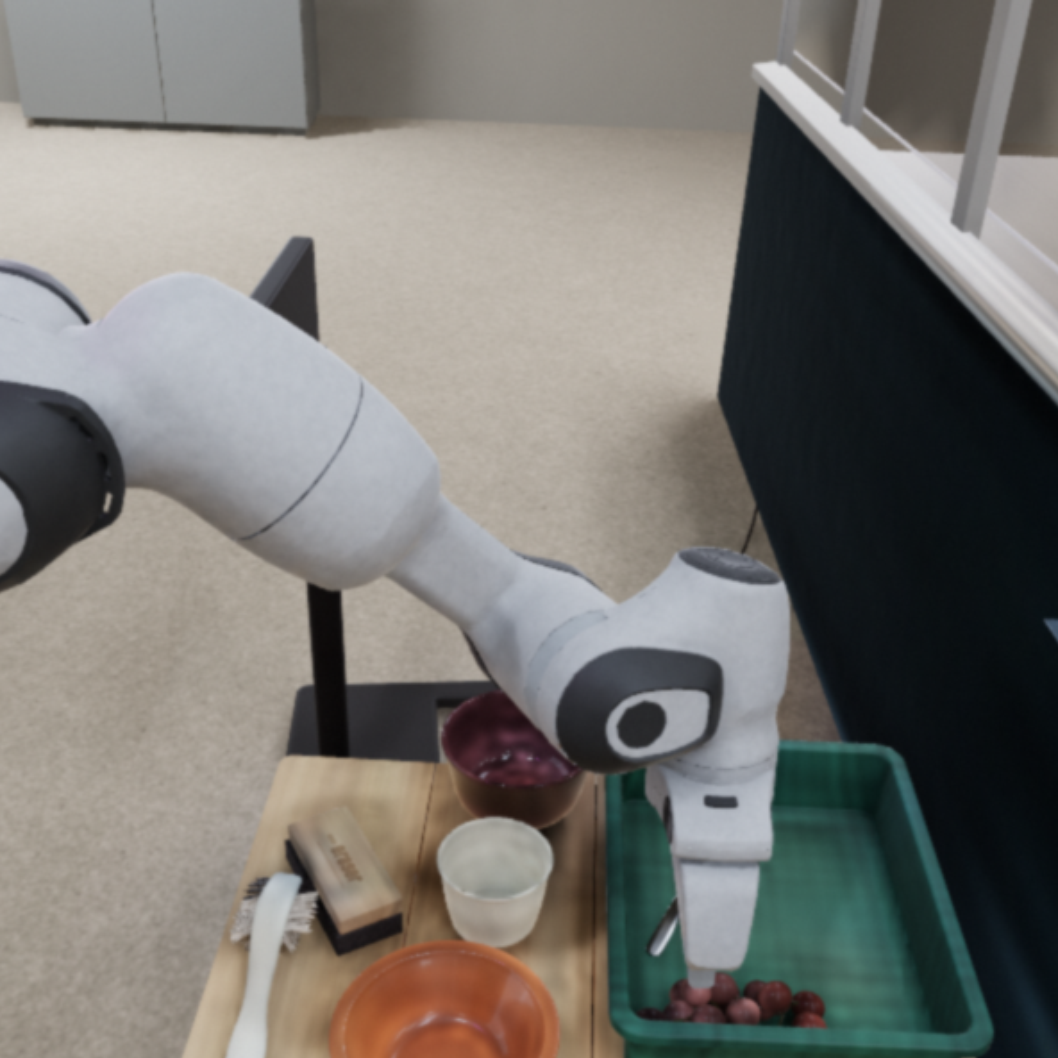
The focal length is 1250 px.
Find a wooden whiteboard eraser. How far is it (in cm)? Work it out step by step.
Pixel: (324, 856)
Opposite edges: (318, 892), (380, 860)
Span in pixels = sqrt((380 - 318)^2 + (892 - 860)^2) = 70 px
True span ≈ 5.7 cm
Distance from the camera = focal length * true span / span in pixels = 1250 * 5.7 / 70 = 101.8 cm
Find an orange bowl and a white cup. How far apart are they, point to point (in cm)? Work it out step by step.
Orange bowl: at (458, 1024), depth ≈ 94.5 cm
White cup: at (510, 871), depth ≈ 106.2 cm
Difference in the image plane ≈ 9.5 cm
Depth difference = 106.2 - 94.5 = 11.7 cm
Straight-line distance = sqrt(difference in the image plane^2 + depth difference^2) = sqrt(9.5^2 + 11.7^2) = 15.1 cm
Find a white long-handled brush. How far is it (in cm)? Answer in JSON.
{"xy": [245, 1055], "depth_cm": 89.7}
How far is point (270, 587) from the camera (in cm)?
230.5
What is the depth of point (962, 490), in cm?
152.6
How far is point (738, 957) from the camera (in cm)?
79.6
